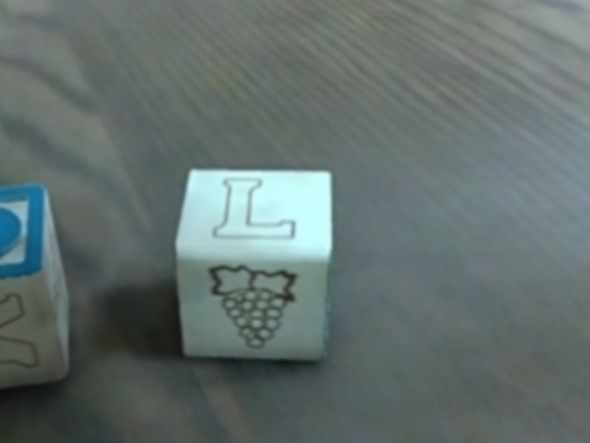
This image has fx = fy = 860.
From the lens, the surface at (126,362) is about eighteen centimetres away.
Looking at the surface at (141,283) and the white cube located at (258,276), the camera sits closer to the white cube located at (258,276).
The distance from the camera to the surface at (2,126) comes out to twenty-six centimetres.
In the real scene, the white cube located at (258,276) and the surface at (126,362) are separated by four centimetres, point to point.
As for the surface at (294,11) and the surface at (581,227), the farther away is the surface at (294,11).
The distance from the surface at (259,168) to the surface at (141,283) is six centimetres.
